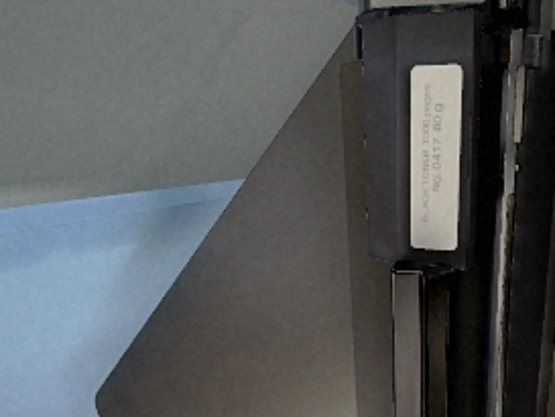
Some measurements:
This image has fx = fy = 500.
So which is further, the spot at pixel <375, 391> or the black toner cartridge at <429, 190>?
spot at pixel <375, 391>
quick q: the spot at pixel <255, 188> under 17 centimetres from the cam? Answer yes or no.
no
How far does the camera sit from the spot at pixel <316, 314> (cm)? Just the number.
24.5
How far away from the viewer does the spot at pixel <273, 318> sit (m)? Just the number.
0.260
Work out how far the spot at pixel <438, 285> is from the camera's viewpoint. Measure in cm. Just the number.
14.1
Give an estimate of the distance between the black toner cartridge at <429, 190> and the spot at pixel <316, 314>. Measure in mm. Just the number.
125
